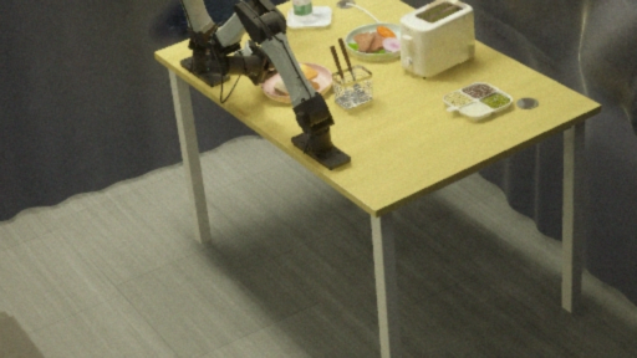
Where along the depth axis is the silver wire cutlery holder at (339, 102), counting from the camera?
About 409 centimeters.
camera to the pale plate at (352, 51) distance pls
About 432 centimeters.
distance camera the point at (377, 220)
About 371 centimeters.
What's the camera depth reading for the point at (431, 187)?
About 371 centimeters.
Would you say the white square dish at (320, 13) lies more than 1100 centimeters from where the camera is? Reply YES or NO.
NO.
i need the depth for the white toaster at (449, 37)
About 416 centimeters.
